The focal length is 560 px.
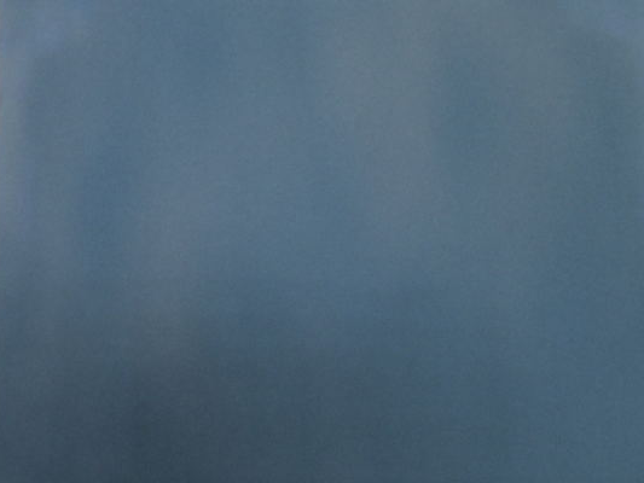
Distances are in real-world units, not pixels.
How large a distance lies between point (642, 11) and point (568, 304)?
18 millimetres

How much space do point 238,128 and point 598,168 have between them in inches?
0.74

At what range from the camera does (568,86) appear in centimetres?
2.9

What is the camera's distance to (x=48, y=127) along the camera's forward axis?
0.032 metres

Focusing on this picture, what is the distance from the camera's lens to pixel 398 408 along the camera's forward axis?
25mm

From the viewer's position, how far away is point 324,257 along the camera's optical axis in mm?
26

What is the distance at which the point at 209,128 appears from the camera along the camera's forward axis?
0.092 feet

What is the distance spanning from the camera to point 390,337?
0.026m

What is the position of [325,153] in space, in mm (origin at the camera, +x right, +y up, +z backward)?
(0, 4, -27)

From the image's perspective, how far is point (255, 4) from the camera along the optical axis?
2.9 centimetres

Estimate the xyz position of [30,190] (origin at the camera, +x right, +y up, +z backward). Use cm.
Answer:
(-1.7, 0.3, -3.2)

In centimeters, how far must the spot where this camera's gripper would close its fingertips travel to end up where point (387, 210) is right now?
5.4

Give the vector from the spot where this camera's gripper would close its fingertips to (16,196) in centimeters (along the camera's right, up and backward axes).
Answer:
(-2.1, 0.1, 4.7)

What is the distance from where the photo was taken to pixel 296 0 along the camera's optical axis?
28mm

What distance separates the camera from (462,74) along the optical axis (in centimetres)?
2.8

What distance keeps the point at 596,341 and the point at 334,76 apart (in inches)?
0.73

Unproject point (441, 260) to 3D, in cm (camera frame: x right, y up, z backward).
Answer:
(0.6, -0.1, -2.6)
